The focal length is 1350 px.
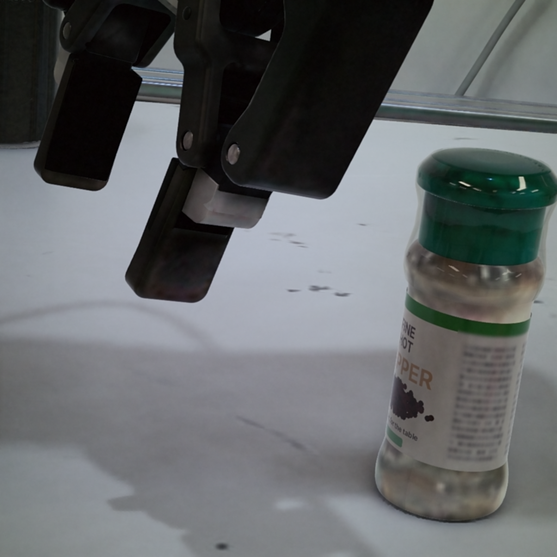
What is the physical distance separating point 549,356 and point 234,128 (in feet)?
0.794

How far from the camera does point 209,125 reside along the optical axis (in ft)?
1.056

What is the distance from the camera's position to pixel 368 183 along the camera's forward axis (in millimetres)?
745

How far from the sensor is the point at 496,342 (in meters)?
0.366

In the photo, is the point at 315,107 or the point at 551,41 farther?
the point at 551,41

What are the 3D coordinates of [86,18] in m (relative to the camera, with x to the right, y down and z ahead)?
(-0.053, -0.072, 0.373)

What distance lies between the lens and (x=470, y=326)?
364mm

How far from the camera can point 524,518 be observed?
38.8 centimetres

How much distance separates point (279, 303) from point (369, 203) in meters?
0.175

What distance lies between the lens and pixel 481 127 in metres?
1.060

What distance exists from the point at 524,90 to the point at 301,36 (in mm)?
866

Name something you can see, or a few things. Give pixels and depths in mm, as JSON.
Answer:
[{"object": "green capped spice bottle", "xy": [432, 445], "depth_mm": 376}]

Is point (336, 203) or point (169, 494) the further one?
point (336, 203)

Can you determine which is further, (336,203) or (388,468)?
(336,203)

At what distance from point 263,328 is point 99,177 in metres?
0.132

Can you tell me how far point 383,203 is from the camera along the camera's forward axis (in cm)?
70.7

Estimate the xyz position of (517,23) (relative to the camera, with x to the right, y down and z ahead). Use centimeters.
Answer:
(19.7, -21.0, 111.2)

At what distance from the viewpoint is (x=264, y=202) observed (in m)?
0.332
